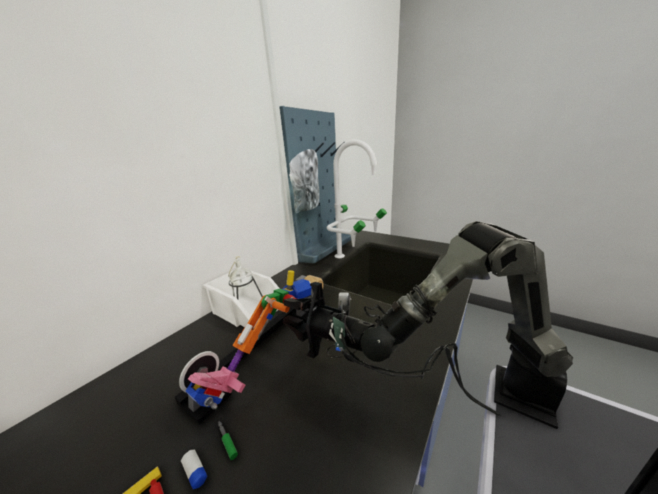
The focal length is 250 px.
Checking: how far is the yellow bar near 155,474 from the blue arched block near 198,390?
138 millimetres.
If you stretched a string from the clear glass vessel near 241,273 straight to the spot at 360,387, how long would it be?
482 millimetres.
Work out which of the clear glass vessel near 241,273 and the spot at 360,387 is closer to the camera.
The spot at 360,387.
